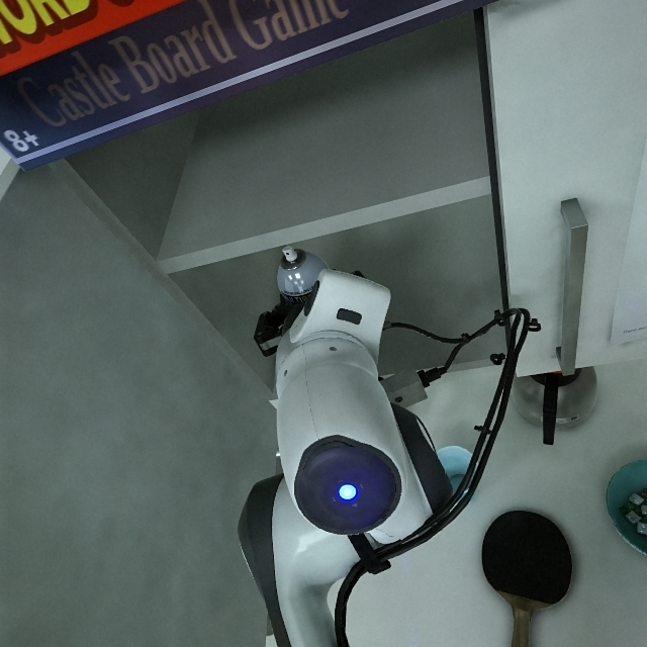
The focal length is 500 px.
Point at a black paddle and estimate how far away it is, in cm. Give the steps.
Position in the image: (510, 562)
Endpoints: (493, 588), (572, 559)
Size in the image = √((572 − 493)² + (588 − 559)²) = 84 px
Actual size ≈ 14.8 cm
Depth = focal length × actual size ÷ size in the image = 500 × 14.8 ÷ 84 = 88.1 cm
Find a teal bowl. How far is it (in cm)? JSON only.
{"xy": [616, 497], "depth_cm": 90.9}
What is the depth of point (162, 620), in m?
0.396
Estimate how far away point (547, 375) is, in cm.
93.2
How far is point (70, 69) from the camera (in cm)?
28.8
